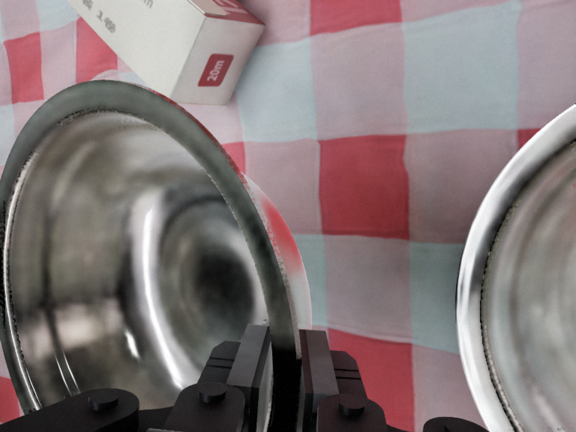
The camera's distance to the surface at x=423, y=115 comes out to 0.22 m.
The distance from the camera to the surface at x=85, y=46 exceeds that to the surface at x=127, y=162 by 0.13 m.
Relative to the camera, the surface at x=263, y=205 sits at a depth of 0.16 m.
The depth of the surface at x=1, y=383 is 0.46 m.
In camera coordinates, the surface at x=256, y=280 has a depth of 0.20 m.
